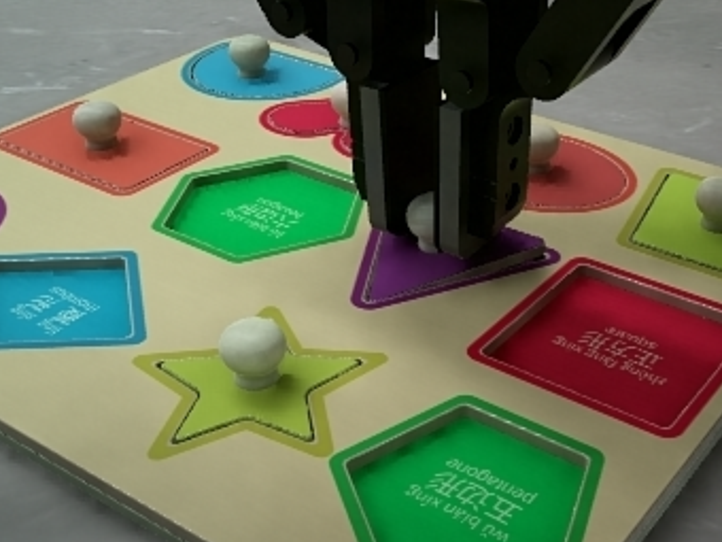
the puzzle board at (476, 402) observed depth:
21.6 centimetres
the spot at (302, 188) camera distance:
30.3 centimetres
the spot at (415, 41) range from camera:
24.7 centimetres
